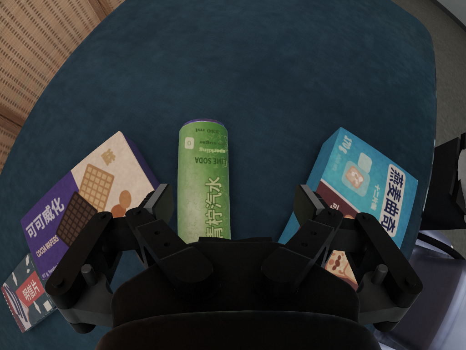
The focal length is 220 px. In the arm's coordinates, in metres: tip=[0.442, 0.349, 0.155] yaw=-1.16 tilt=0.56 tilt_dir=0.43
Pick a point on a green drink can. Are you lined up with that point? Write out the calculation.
Green drink can: at (196, 211)
Spot straight below the gripper: (233, 204)
Offset right in the image ≈ -0.035 m
Offset up in the image ≈ -0.011 m
Image right, in the arm's axes = (cos(yaw), sin(yaw)) = (cos(-1.16), sin(-1.16)) = (0.399, -0.917)
Image up, in the arm's axes = (-sin(yaw), cos(yaw)) = (0.917, 0.399)
Move = offset right × image right + offset up × image up = -0.035 × (0.399, -0.917) + (-0.011) × (0.917, 0.399) = (-0.024, 0.028) m
Target = tip + move = (0.442, 0.349) + (-0.024, 0.028) = (0.418, 0.377) m
Length of the move = √((-0.024)² + 0.028²) = 0.037 m
Lined up (within 0.02 m)? 0.037 ≥ 0.02, so no
